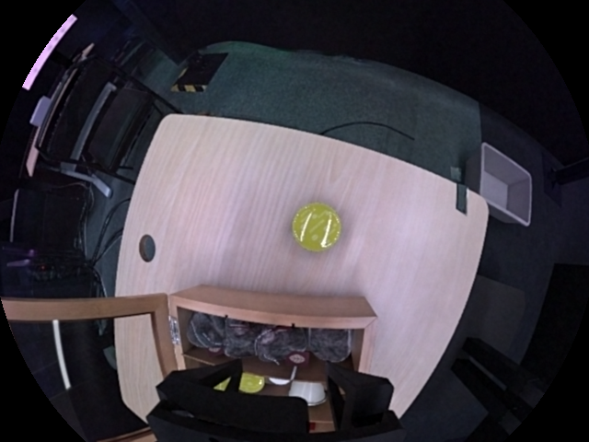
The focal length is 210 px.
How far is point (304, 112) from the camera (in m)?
0.936
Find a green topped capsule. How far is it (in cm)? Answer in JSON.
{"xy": [307, 228], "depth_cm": 22.3}
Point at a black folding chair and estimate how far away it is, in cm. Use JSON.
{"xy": [110, 149], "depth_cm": 65.2}
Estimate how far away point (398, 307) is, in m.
0.236
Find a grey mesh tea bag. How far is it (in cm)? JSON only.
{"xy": [282, 346], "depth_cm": 19.7}
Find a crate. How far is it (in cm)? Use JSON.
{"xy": [499, 176], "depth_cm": 71.4}
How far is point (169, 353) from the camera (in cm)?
19.2
